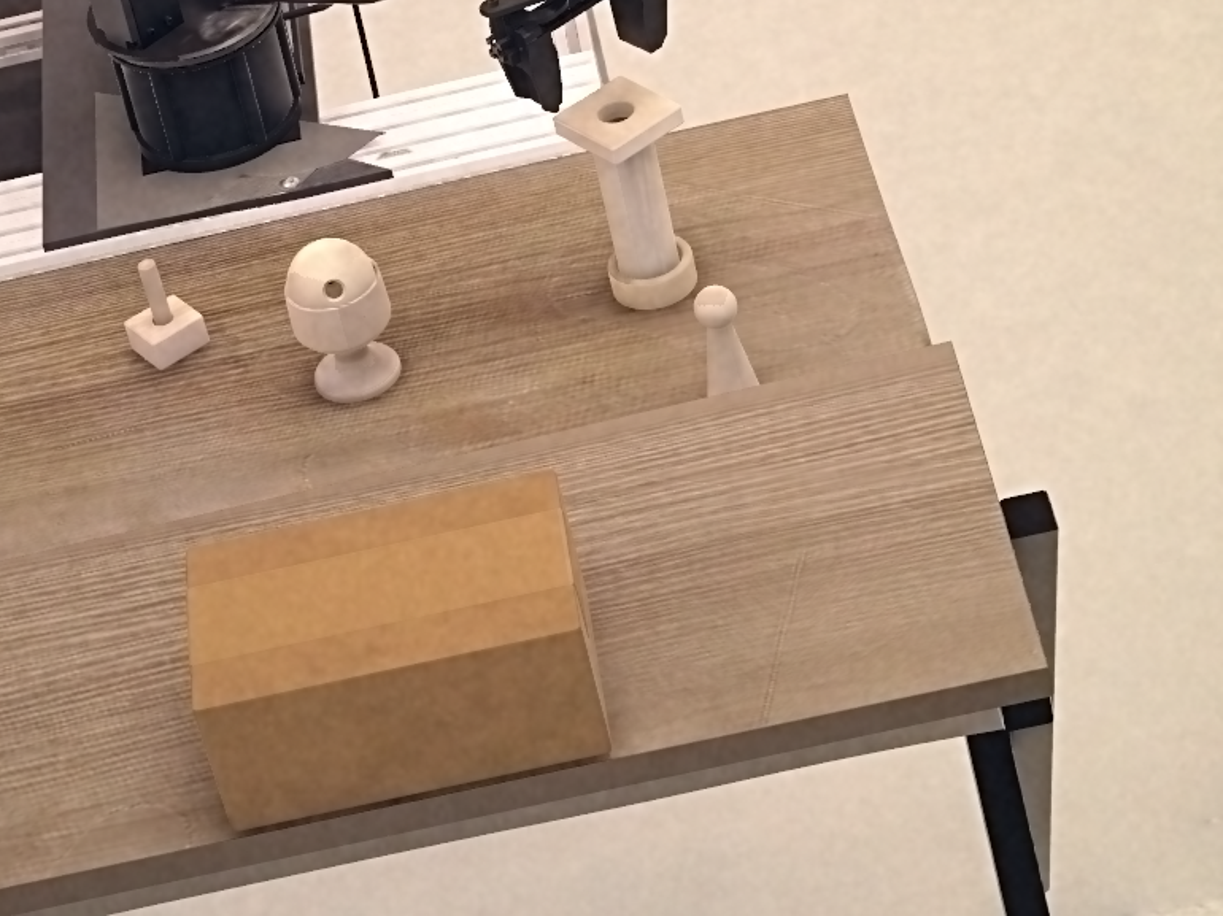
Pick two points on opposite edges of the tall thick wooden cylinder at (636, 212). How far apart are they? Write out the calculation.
Actual span ≈ 2.9 cm
Edge pixels: (608, 219), (668, 206)
Span in the image = √((668 − 608)² + (219 − 206)²) = 61 px
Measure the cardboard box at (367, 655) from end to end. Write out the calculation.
Actual span ≈ 15.1 cm
Edge pixels: (192, 693), (589, 609)
Span in the image = √((589 − 192)² + (693 − 609)²) = 406 px
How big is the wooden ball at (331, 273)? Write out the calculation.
Actual span ≈ 4.1 cm
Edge pixels: (287, 273), (374, 273)
Span in the image = 374 − 287 = 87 px
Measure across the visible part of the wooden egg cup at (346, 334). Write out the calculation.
Actual span ≈ 3.9 cm
Edge pixels: (309, 347), (388, 321)
Span in the image = √((388 − 309)² + (347 − 321)²) = 83 px
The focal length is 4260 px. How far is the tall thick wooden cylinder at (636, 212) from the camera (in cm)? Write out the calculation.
Depth = focal length × actual span / span in the image = 4260 × 2.9 / 61 = 202.5 cm
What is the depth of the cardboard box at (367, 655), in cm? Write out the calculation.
Depth = focal length × actual span / span in the image = 4260 × 15.1 / 406 = 158.4 cm
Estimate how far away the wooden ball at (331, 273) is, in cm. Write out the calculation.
Depth = focal length × actual span / span in the image = 4260 × 4.1 / 87 = 200.8 cm
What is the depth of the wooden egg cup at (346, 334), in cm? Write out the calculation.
Depth = focal length × actual span / span in the image = 4260 × 3.9 / 83 = 200.2 cm
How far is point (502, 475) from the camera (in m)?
1.75
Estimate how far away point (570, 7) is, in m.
1.95
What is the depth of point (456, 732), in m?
1.59
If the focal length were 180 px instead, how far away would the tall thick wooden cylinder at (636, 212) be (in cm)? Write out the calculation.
Depth = focal length × actual span / span in the image = 180 × 2.9 / 61 = 8.6 cm
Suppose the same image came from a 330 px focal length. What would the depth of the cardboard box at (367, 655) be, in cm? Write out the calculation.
Depth = focal length × actual span / span in the image = 330 × 15.1 / 406 = 12.3 cm
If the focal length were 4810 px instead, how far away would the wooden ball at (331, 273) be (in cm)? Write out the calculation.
Depth = focal length × actual span / span in the image = 4810 × 4.1 / 87 = 226.7 cm
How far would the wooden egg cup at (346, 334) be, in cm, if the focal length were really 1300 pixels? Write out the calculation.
Depth = focal length × actual span / span in the image = 1300 × 3.9 / 83 = 61.1 cm
